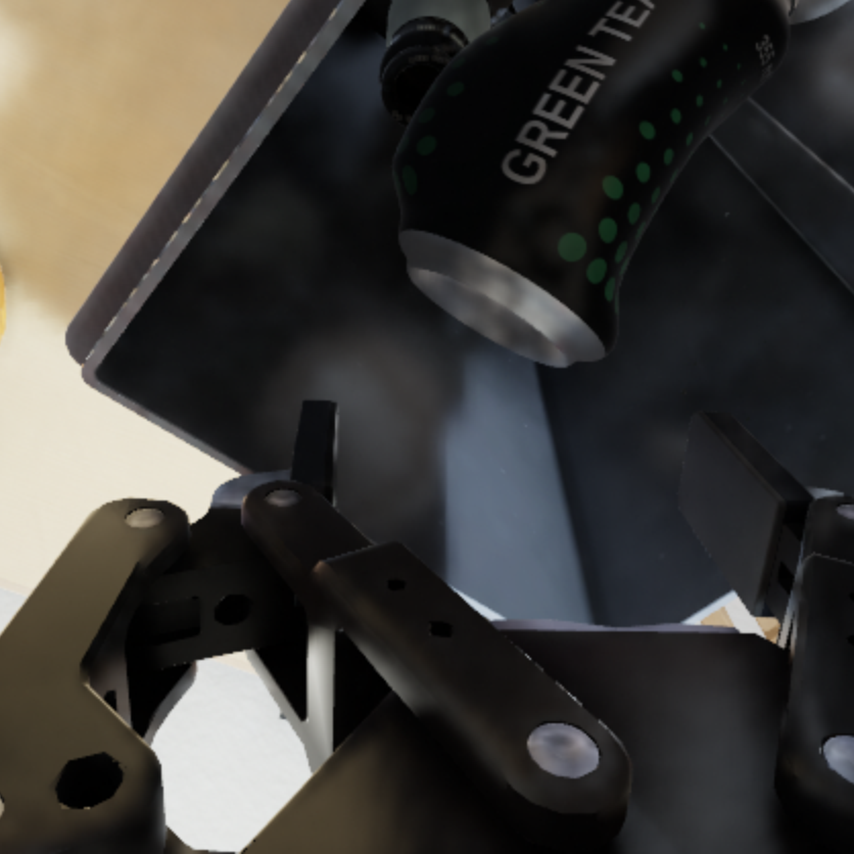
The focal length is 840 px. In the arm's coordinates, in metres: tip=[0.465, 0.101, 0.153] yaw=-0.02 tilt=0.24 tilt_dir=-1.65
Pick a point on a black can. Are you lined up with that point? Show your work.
Black can: pixel (618, 64)
Spot straight below the gripper: (480, 279)
Gap right in the picture ≈ 0.024 m
Gap up in the picture ≈ 0.059 m
Picture right, in the arm's axes = (cos(yaw), sin(yaw)) = (cos(-0.02), sin(-0.02)) = (1.000, -0.020)
Picture up, in the arm's axes = (-sin(yaw), cos(yaw)) = (0.020, 1.000)
Move = gap right · picture right + gap up · picture up = 0.024 · (1.000, -0.020) + 0.059 · (0.020, 1.000) = (0.025, 0.059) m
Goal = tip + move = (0.465, 0.101) + (0.025, 0.059) = (0.490, 0.160) m
Distance to move = √(0.025² + 0.059²) = 0.064 m
Lined up (within 0.02 m)? 0.064 ≥ 0.02, so no
